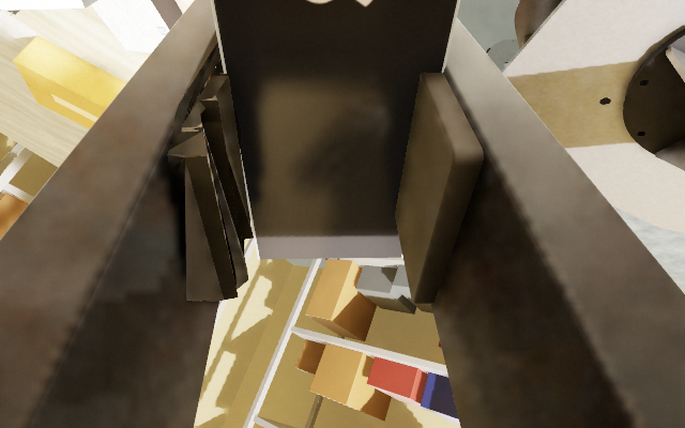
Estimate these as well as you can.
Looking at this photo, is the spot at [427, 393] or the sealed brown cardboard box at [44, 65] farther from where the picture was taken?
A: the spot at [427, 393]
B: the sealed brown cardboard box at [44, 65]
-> A
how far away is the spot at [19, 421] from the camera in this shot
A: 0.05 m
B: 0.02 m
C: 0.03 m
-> B
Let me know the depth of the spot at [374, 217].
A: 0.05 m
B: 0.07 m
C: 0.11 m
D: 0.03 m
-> B
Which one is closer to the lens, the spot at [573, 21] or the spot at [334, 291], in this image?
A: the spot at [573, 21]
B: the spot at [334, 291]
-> A
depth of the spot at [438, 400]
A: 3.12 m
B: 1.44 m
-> B
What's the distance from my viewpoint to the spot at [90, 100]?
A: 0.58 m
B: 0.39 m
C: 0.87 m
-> A
